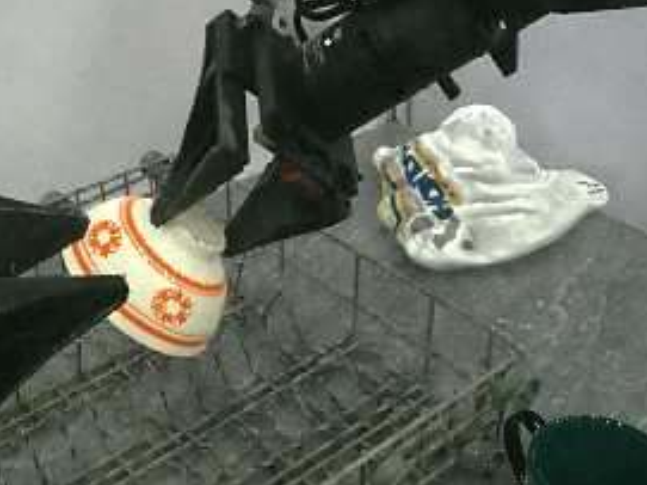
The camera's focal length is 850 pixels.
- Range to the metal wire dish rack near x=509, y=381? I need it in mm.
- 615 millimetres
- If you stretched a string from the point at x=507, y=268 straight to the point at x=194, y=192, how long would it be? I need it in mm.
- 499 millimetres
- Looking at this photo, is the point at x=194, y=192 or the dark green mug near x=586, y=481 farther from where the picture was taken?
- the dark green mug near x=586, y=481
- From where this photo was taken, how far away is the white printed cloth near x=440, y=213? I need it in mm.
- 893 millimetres
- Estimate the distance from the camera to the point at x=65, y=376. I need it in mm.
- 743 millimetres
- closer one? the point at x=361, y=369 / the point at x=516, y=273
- the point at x=361, y=369
